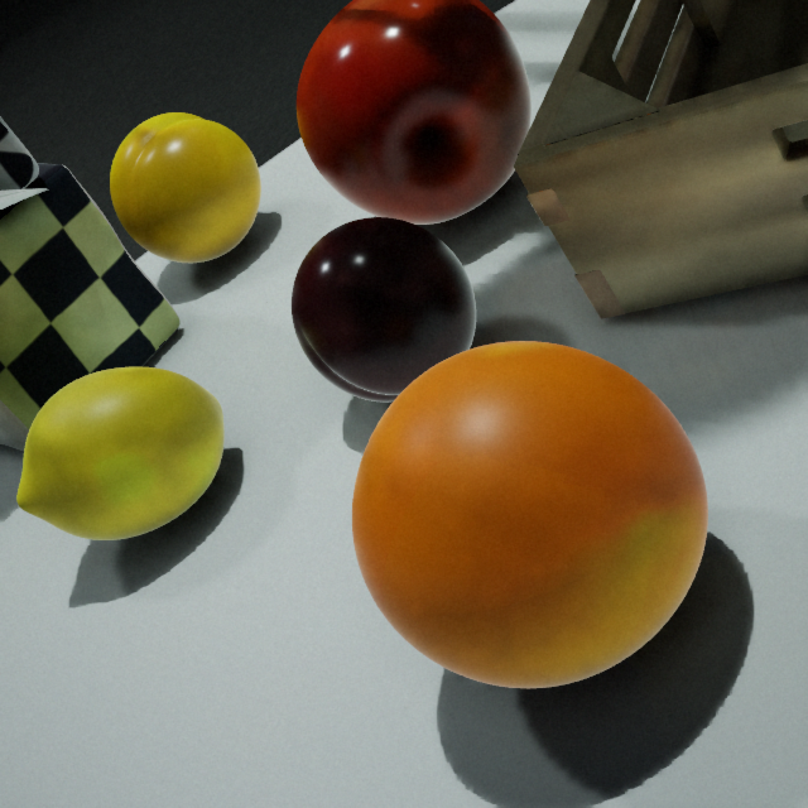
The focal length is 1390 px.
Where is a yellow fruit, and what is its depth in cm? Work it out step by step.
Position in the image: (181, 190)
Edges: (112, 164), (257, 212)
Size in pixels = √((257 - 112)² + (212 - 164)²) = 153 px
True size ≈ 5.8 cm
Distance = focal length × true size / size in pixels = 1390 × 5.8 / 153 = 52.7 cm
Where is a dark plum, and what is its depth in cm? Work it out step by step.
Position in the image: (375, 307)
Edges: (305, 354), (453, 253)
Size in pixels = √((453 - 305)² + (354 - 253)²) = 179 px
True size ≈ 5.0 cm
Distance = focal length × true size / size in pixels = 1390 × 5.0 / 179 = 38.8 cm
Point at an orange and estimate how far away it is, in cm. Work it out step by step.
Position in the image: (548, 463)
Edges: (370, 436), (686, 594)
Size in pixels = √((686 - 370)² + (594 - 436)²) = 353 px
True size ≈ 6.8 cm
Distance = focal length × true size / size in pixels = 1390 × 6.8 / 353 = 26.8 cm
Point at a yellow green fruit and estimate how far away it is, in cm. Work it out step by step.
Position in the image: (96, 452)
Edges: (26, 438), (218, 469)
Size in pixels = √((218 - 26)² + (469 - 438)²) = 194 px
True size ≈ 5.6 cm
Distance = focal length × true size / size in pixels = 1390 × 5.6 / 194 = 40.1 cm
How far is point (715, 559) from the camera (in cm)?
29.5
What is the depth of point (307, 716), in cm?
32.6
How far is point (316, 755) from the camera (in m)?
0.315
